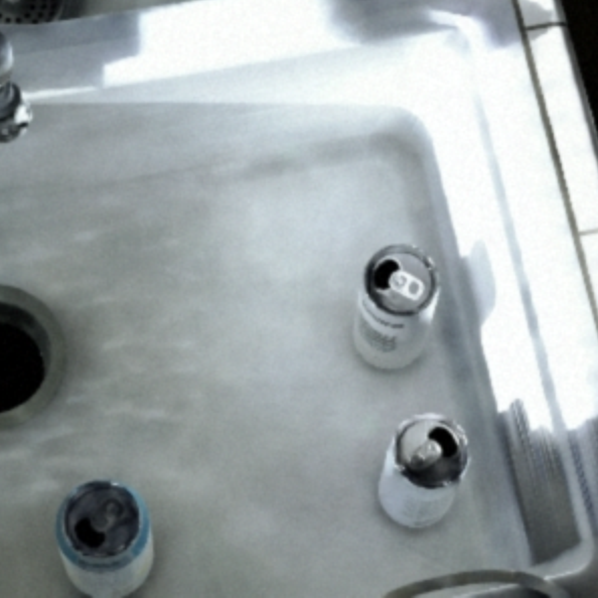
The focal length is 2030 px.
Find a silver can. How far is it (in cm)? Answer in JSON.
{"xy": [421, 498], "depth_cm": 141.8}
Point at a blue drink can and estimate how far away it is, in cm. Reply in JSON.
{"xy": [117, 546], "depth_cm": 139.9}
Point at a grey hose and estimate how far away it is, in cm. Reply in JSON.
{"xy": [546, 588], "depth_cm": 128.5}
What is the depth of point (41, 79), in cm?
138.5
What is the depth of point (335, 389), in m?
1.572
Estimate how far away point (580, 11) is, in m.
2.477
